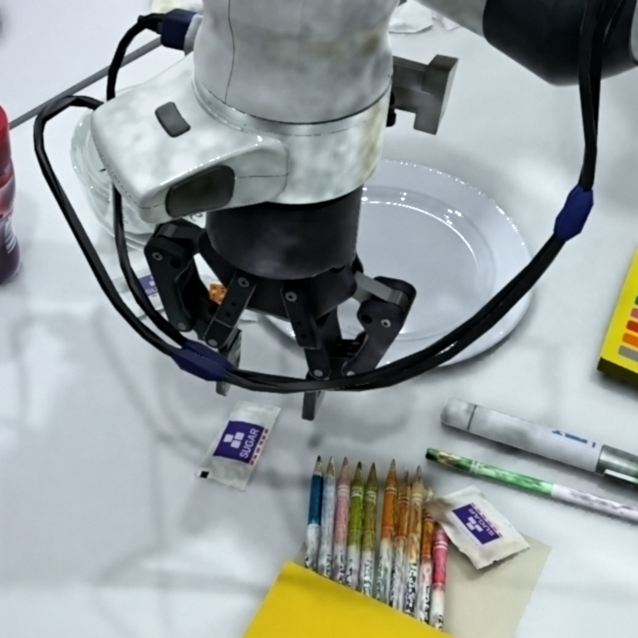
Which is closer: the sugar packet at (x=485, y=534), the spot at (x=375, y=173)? sugar packet at (x=485, y=534)
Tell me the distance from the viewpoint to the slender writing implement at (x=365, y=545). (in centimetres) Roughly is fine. 77
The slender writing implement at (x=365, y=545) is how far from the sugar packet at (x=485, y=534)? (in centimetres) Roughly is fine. 7
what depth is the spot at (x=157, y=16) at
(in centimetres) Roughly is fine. 73
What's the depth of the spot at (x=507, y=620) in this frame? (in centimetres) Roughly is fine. 75
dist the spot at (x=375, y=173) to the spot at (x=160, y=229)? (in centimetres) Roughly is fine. 28
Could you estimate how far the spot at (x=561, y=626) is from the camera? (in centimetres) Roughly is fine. 75
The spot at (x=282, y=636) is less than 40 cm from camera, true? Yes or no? no
